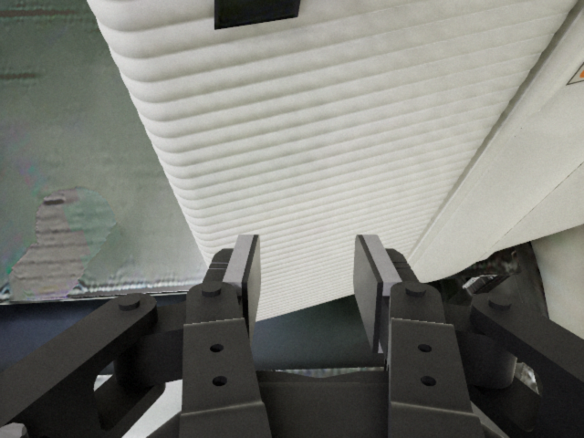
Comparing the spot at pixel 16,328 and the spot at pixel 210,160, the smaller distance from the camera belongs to the spot at pixel 210,160.
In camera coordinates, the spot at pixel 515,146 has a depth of 195 millimeters.
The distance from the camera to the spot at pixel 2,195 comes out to 444 millimeters.
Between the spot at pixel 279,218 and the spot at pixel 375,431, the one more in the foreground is the spot at pixel 375,431.
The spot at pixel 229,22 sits 101 millimeters from the camera.
